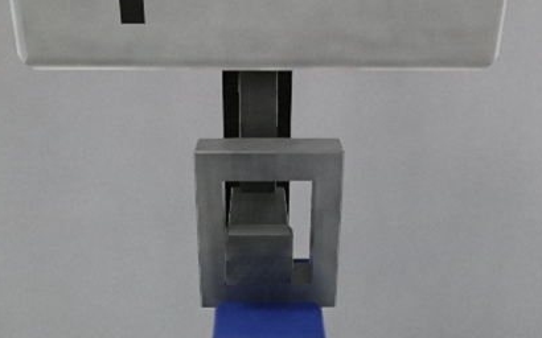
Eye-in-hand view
What is the depth value of the surface at (x=90, y=234)?
A. 0.24 m
B. 0.06 m
C. 0.03 m
D. 0.12 m
A.
Estimate, in the real 3D scene, the distance from the surface at (x=90, y=234) to the surface at (x=356, y=102).
A. 0.02 m
B. 0.12 m
C. 0.03 m
D. 0.06 m
B.
depth from camera for the surface at (x=61, y=33)
A. 0.07 m
B. 0.13 m
A.
Estimate the distance that separates the surface at (x=246, y=238) and the surface at (x=61, y=33).
0.03 m.
